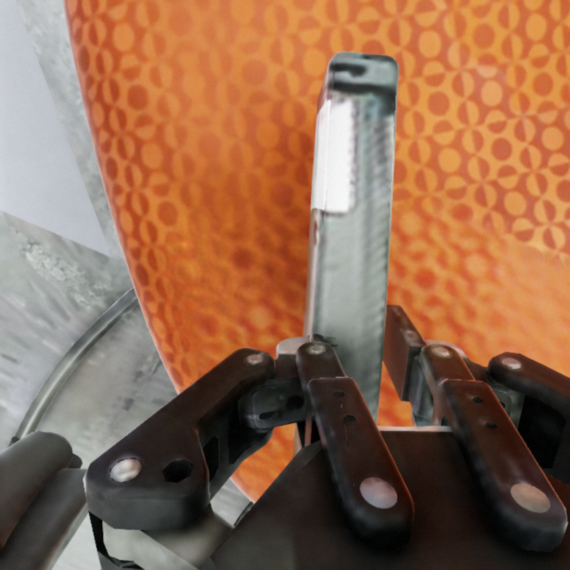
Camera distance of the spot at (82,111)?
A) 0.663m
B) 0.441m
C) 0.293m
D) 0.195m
A
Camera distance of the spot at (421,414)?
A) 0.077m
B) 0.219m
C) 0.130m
C
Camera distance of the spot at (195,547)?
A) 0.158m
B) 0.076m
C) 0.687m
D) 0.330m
B
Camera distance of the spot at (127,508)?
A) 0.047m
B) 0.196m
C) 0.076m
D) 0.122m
C
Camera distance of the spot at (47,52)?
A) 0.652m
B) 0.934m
A
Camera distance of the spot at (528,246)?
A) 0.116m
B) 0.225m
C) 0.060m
B
